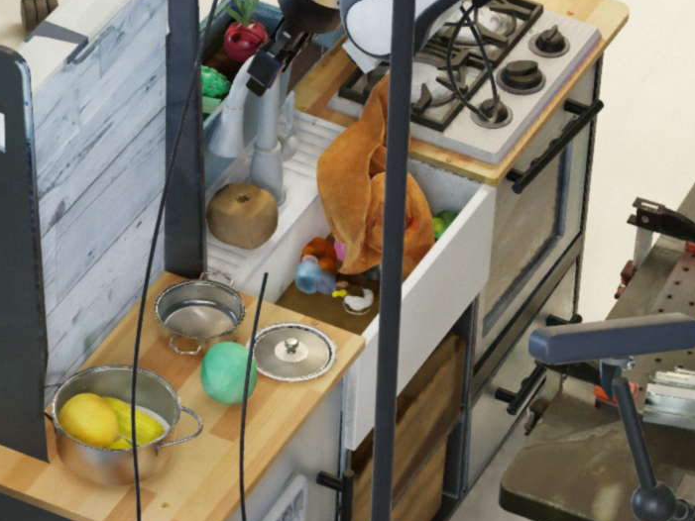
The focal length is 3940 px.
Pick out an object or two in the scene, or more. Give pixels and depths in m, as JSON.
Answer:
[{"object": "grey faucet spout", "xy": [233, 138], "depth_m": 4.325}, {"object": "small silver pot", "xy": [199, 311], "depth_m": 4.331}, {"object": "brown rounded block", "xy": [244, 209], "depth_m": 4.381}]

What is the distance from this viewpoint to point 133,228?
426.4 centimetres

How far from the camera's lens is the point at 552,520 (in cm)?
392.8

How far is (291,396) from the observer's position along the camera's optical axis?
4.229 m

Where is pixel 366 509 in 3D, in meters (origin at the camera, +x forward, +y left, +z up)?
(4.547, -0.022, -0.288)

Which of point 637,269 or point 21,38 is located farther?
point 21,38

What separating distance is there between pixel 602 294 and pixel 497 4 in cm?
63.5

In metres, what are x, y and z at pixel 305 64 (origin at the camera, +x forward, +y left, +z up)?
(4.657, 0.049, 0.232)

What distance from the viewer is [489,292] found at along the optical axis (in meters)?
4.759

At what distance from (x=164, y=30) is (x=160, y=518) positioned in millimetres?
518

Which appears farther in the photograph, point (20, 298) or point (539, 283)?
point (539, 283)

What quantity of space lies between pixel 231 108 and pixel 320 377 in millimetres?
316

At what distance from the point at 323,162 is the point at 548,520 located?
71.4 centimetres

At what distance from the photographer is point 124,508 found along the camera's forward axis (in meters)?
4.083

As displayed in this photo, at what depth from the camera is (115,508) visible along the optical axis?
408.3 centimetres

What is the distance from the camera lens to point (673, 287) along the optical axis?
164.36 inches

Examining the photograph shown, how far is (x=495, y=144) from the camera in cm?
456.5

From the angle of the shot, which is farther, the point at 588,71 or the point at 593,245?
the point at 593,245
